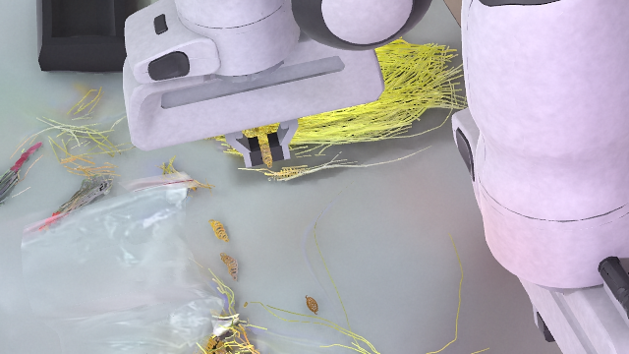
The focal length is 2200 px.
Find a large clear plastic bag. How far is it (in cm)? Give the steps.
Position in the image: (140, 291)
Edge pixels: (28, 297), (194, 260)
Apparent size = sqrt((194 - 28)**2 + (297 - 260)**2) = 170 px
Physical size ~ 13.2 cm
Distance = focal length * physical size / apparent size = 2200 * 13.2 / 170 = 170.8 cm
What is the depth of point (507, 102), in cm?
98.4
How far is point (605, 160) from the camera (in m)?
1.007
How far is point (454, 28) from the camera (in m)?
1.909
